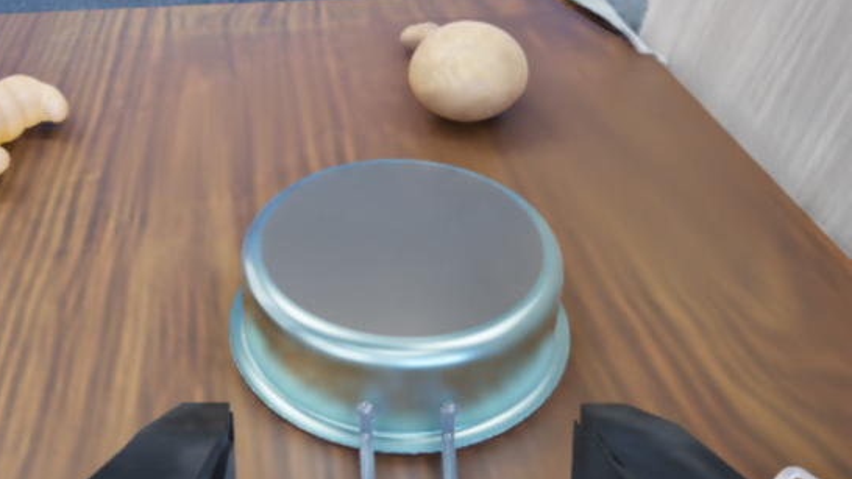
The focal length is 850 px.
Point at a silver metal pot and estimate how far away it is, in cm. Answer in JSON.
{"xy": [445, 322], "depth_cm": 20.8}
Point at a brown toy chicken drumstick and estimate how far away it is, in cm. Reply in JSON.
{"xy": [492, 72], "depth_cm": 32.3}
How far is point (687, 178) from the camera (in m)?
0.32
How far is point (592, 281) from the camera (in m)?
0.27
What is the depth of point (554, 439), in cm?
21.7
